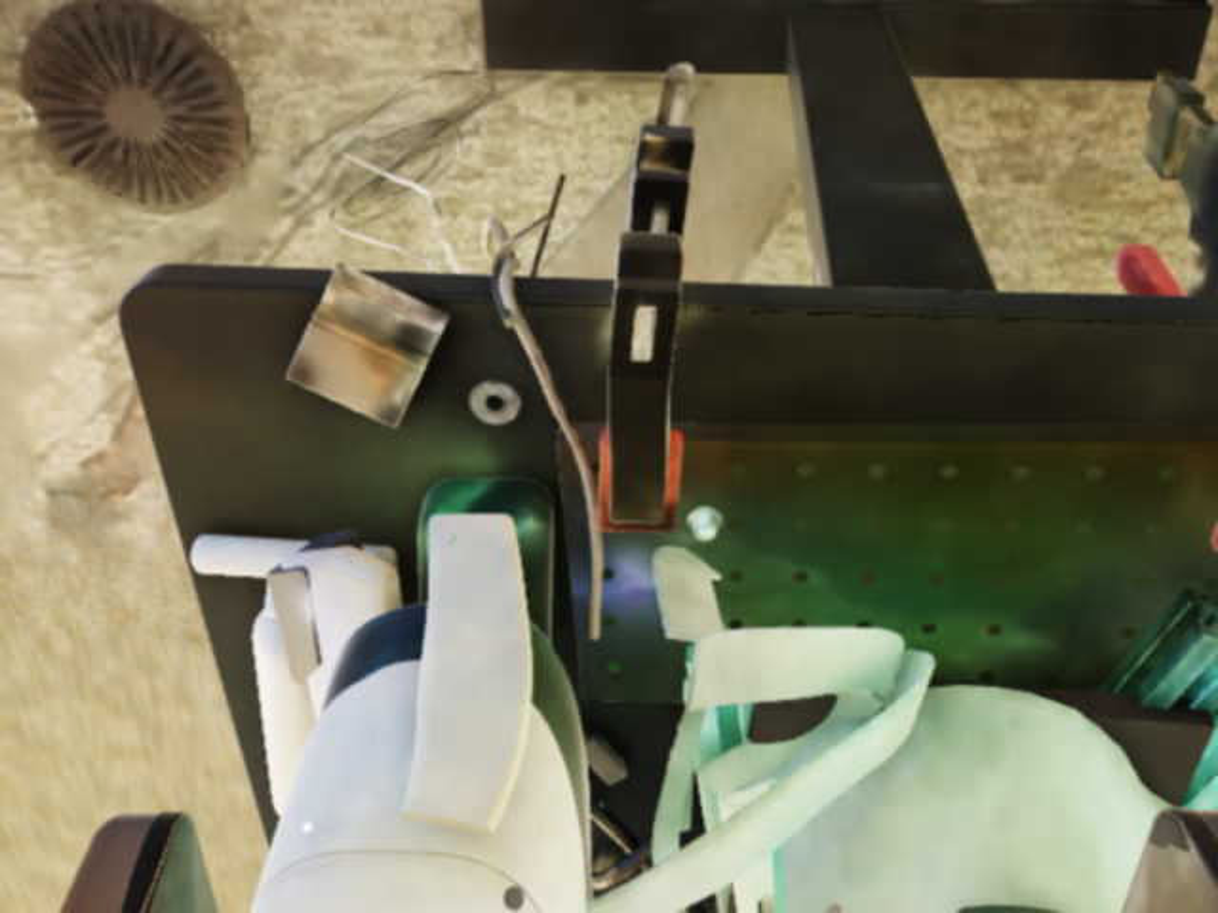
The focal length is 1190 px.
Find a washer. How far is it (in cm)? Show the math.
Pixel: (493, 388)
Edges: (470, 401), (519, 401)
Span in pixels = 519 - 470 = 49 px
Actual span: about 1.8 cm
Depth = focal length * actual span / span in pixels = 1190 * 1.8 / 49 = 43.7 cm
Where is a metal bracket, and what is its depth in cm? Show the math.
Pixel: (364, 335)
Edges: (340, 402), (393, 289)
Span in pixels = sqrt((393 - 340)^2 + (402 - 289)^2) = 125 px
Actual span: about 4.5 cm
Depth = focal length * actual span / span in pixels = 1190 * 4.5 / 125 = 42.8 cm
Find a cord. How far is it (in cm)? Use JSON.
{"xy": [594, 632], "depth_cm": 47.7}
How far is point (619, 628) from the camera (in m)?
0.486
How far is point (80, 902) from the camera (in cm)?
8.1
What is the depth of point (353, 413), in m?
0.453
